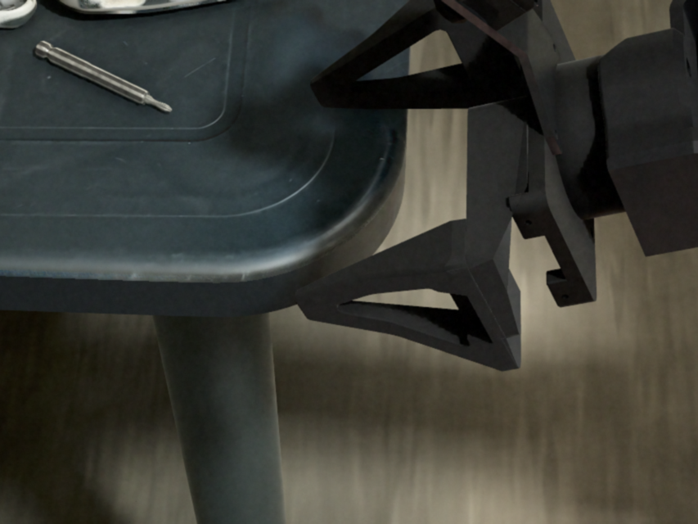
How far from the camera would you say the small silver screwdriver at (x=127, y=87) is? Use centimetres. -> 92.0 cm.
I'm trying to tell which is farther from the camera, point (x=249, y=382) or point (x=643, y=136). -> Point (x=249, y=382).
please estimate depth for point (x=202, y=363)
Use centimetres. -> 104.3 cm.
